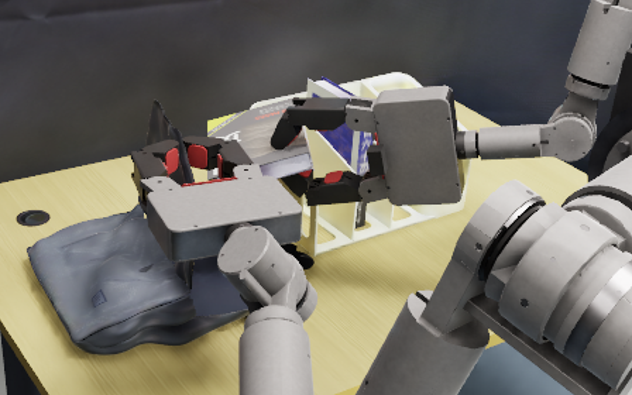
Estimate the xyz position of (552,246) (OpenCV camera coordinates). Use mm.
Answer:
(167, 34, 728)

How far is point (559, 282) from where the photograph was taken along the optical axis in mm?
719

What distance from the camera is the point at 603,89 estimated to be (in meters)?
1.460

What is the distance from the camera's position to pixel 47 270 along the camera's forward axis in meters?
1.618

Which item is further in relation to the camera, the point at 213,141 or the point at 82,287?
the point at 82,287

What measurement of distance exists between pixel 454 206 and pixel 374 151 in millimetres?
468

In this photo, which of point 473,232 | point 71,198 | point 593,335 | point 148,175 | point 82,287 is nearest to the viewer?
point 593,335

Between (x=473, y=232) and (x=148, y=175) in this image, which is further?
(x=148, y=175)

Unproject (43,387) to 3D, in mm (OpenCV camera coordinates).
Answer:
(-382, 266, 1431)

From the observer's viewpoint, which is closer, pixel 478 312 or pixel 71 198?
pixel 478 312

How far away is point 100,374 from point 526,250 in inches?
34.53

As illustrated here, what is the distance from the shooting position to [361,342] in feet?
5.141

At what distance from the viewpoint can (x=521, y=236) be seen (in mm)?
742

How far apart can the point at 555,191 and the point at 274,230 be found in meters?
0.938

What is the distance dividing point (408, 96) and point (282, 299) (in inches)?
20.76

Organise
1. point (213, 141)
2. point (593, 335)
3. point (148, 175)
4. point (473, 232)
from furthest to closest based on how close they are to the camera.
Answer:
point (213, 141), point (148, 175), point (473, 232), point (593, 335)

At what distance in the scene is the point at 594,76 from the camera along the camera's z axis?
56.86 inches

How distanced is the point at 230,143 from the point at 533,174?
0.859 meters

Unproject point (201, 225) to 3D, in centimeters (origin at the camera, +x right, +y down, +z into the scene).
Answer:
(-13.9, 3.3, 123.9)

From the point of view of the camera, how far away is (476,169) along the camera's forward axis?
6.937ft

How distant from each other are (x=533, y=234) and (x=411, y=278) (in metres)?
0.999

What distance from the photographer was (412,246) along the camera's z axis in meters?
1.829

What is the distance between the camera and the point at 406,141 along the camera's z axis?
152.0 cm
